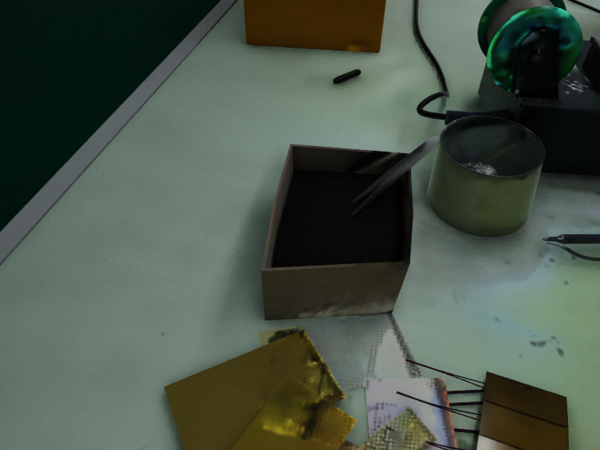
(1) So which is further, the olive green tin can near (501, 206) or the surface at (262, 352)?
Solution: The olive green tin can near (501, 206)
(2) So which is further, the surface at (473, 51) or the surface at (503, 32)?
Solution: The surface at (473, 51)
(3) So which is further, the surface at (211, 21) or the surface at (192, 76)?
Solution: The surface at (211, 21)
(4) is the camera less than 1 m away from the surface at (264, 9)
Reply YES or NO.
Solution: YES
(5) What depth does the camera see the surface at (244, 66) at?
Solution: Around 0.640 m
(6) How far is the surface at (503, 32) from the olive green tin can near (501, 206)?
Solution: Around 0.143 m
(7) Find the real distance, not the image one, between the surface at (262, 352) and the surface at (244, 66).
Solution: Around 0.396 m
